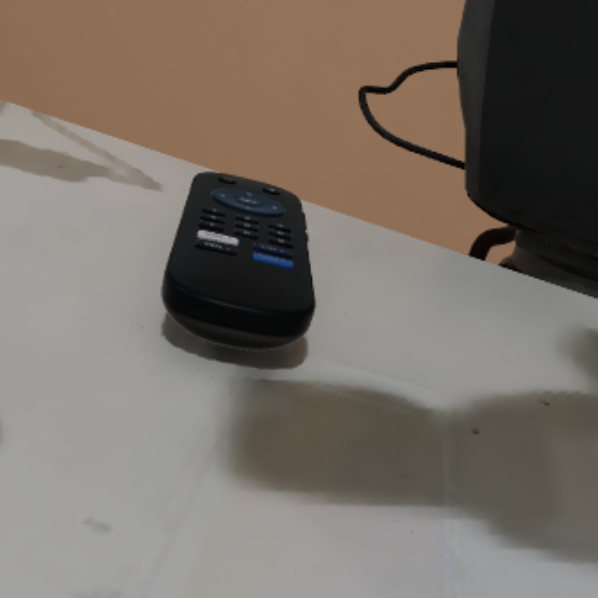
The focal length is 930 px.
[request] the camera and the spot at pixel column 282, row 231 more than 20 inches apart?
[reply] No
[request] Estimate, in the real 3D scene, the distance from the spot at pixel column 213, row 195 to the black remote control near column 227, row 249.
[reply] Roughly 2 inches.
[request] Of the spot at pixel column 213, row 195 and the black remote control near column 227, row 249, which has the smaller depth?
[reply] It's the black remote control near column 227, row 249.
[request] Which is farther away in this picture, the spot at pixel column 207, row 297 or the spot at pixel column 215, row 222?
[reply] The spot at pixel column 215, row 222.
